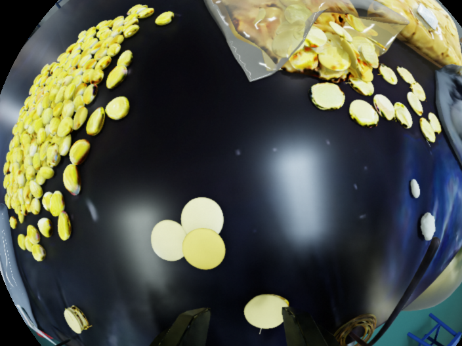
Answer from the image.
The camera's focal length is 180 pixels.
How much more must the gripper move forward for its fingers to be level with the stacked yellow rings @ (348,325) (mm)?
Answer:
Along the gripper's pointing direction, the stacked yellow rings @ (348,325) lies ahead of the fingertips by 28mm.
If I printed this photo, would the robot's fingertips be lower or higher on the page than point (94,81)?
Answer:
The robot's fingertips are lower in the photo.
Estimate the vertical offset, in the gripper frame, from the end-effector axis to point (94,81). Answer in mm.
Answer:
The gripper's vertical error to point (94,81), expressed in its own frame, is 206mm up.
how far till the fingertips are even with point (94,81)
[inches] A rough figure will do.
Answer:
The along-axis distance from the fingertips to point (94,81) works out to 1in.
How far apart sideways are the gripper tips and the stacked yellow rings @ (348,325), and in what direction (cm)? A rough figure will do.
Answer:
The side-to-side move that centers the gripper on the stacked yellow rings @ (348,325) is 9cm right.
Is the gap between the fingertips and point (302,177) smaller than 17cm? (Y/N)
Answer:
Y.
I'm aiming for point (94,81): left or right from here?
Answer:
With the gripper as reference, point (94,81) sits to the left.
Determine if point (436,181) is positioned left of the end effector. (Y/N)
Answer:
N.
